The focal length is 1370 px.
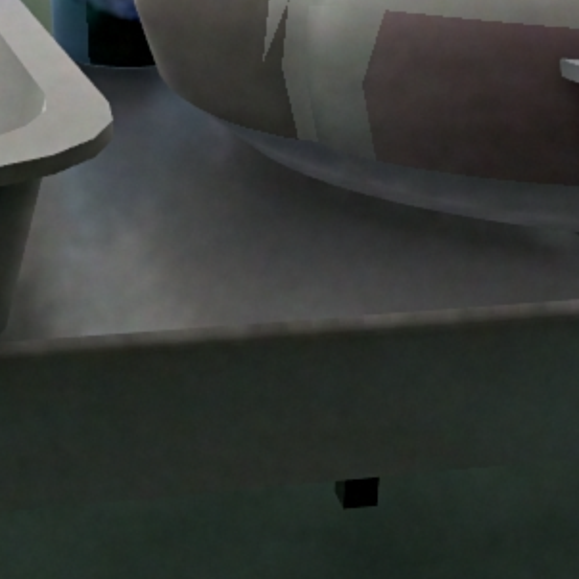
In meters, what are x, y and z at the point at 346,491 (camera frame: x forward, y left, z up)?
(1.549, -0.065, -0.230)

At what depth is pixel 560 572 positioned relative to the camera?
1458mm

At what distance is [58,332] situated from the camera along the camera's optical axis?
24.2cm

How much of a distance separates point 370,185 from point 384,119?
0.026 metres

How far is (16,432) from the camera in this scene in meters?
0.244

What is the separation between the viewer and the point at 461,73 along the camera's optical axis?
261 mm

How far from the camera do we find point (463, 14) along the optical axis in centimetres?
26.1

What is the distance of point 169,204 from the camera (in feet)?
1.000

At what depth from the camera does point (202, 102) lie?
0.308 m

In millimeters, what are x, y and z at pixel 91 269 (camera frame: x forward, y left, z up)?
(269, 39, 4)

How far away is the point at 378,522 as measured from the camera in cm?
153.5

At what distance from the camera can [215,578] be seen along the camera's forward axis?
142.6 cm

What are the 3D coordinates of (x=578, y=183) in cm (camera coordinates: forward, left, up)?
(26.5, -5.5, 2.0)

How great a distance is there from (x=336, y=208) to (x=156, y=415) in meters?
0.078
